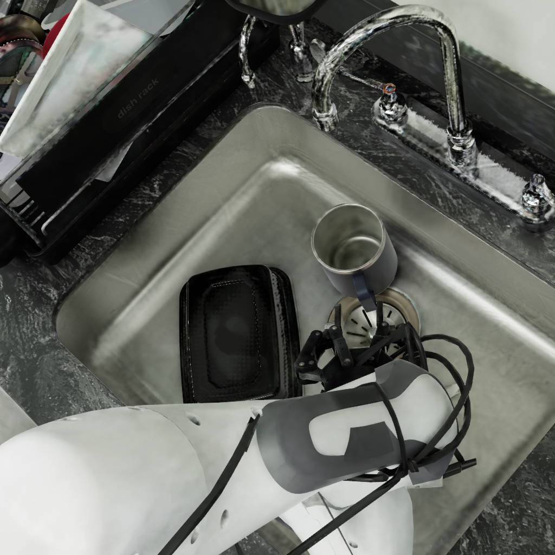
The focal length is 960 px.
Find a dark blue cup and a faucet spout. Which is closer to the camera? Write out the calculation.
Dark blue cup: at (339, 240), depth: about 122.1 cm
Faucet spout: at (444, 27), depth: about 86.2 cm
Depths: 86.2 < 122.1
Closer to the camera: faucet spout
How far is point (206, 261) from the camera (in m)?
1.281
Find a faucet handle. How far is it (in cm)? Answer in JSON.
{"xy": [382, 87], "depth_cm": 108.1}
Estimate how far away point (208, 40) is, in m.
1.117
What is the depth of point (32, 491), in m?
0.488
